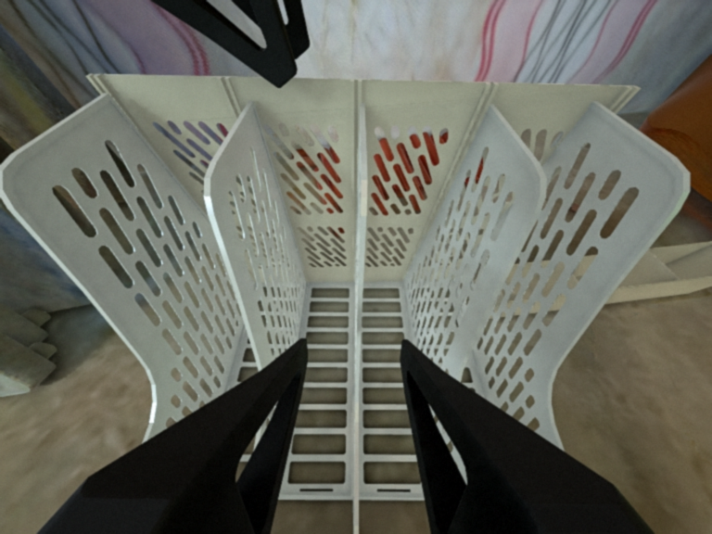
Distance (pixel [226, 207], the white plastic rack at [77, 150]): 3.8 inches
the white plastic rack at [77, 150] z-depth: 4.7 inches
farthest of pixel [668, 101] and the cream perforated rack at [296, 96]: pixel [668, 101]
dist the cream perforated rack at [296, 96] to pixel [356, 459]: 10.4 inches
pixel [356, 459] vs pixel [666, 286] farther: pixel [666, 286]
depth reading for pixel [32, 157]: 4.1 inches
